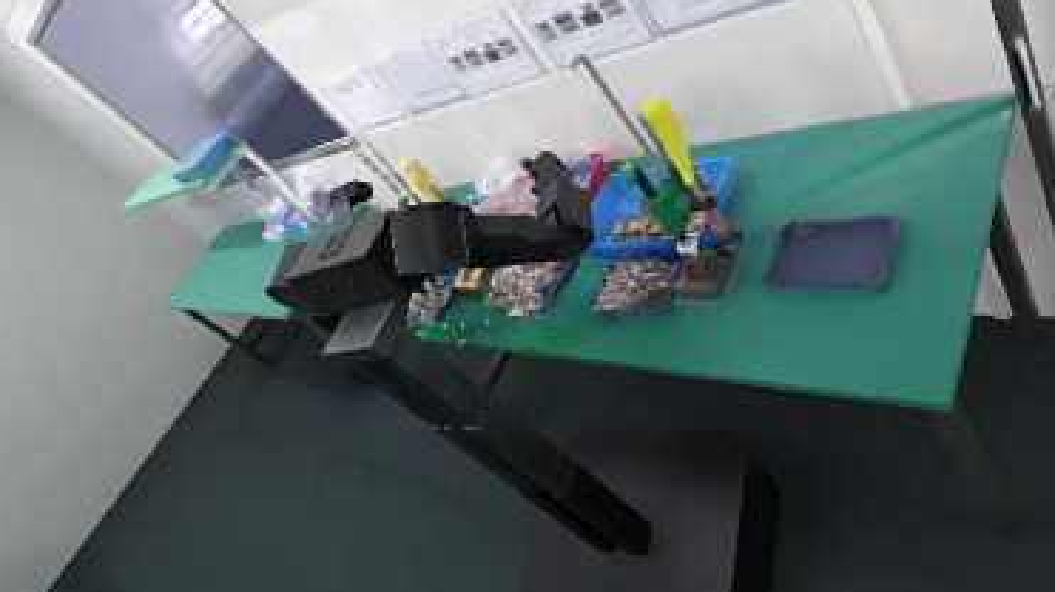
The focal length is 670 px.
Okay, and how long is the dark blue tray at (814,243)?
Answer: approximately 0.22m
